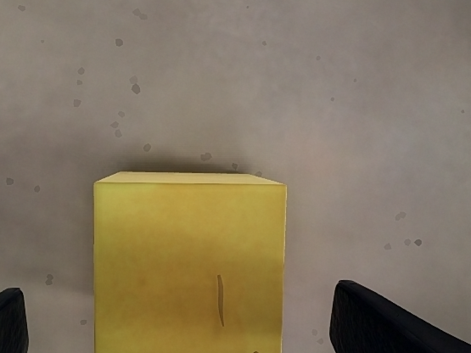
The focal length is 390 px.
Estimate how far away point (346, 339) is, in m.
0.111
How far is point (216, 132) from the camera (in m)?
0.179
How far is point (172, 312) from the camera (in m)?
0.122
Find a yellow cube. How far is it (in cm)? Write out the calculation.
Pixel: (160, 267)
Edge pixels: (94, 271), (284, 271)
Apparent size = 284 − 94 = 190 px
True size ≈ 6.0 cm
Depth = focal length × true size ÷ apparent size = 390 × 6.0 ÷ 190 = 12.3 cm
